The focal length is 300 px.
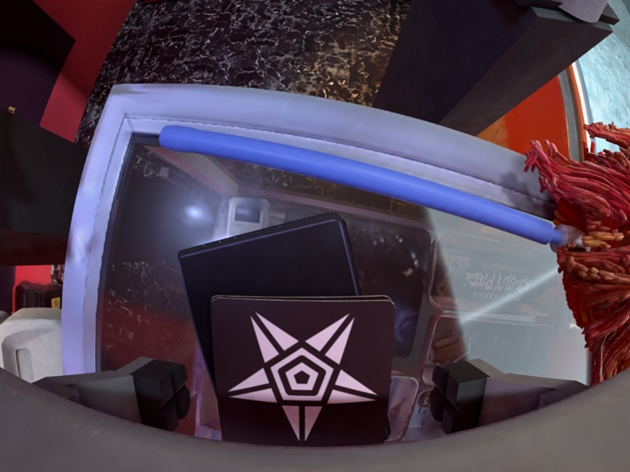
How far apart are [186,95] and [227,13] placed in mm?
1560

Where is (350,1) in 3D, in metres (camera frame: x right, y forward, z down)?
(0.183, 1.174, -1.206)

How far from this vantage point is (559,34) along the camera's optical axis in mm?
147

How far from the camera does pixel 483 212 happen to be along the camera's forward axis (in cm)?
9.2

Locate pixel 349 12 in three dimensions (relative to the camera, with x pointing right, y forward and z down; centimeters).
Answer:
(17.2, 116.8, -111.1)

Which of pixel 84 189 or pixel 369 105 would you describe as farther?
pixel 369 105

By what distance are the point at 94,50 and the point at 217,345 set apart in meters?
1.824

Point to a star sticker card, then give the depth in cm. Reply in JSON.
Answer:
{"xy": [358, 298], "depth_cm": 10.2}

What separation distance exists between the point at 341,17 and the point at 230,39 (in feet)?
1.811

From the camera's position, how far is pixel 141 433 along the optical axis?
0.089 ft

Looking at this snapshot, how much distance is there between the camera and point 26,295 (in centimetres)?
81.8

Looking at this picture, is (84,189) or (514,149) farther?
(514,149)

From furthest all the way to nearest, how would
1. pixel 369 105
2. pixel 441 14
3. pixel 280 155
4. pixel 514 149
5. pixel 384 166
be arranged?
pixel 369 105 → pixel 514 149 → pixel 441 14 → pixel 384 166 → pixel 280 155

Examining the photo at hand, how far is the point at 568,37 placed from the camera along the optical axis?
0.150 m

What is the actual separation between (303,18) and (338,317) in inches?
59.99

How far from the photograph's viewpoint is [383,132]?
4.62 inches

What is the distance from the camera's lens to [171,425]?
6.2cm

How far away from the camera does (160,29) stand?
3.837 ft
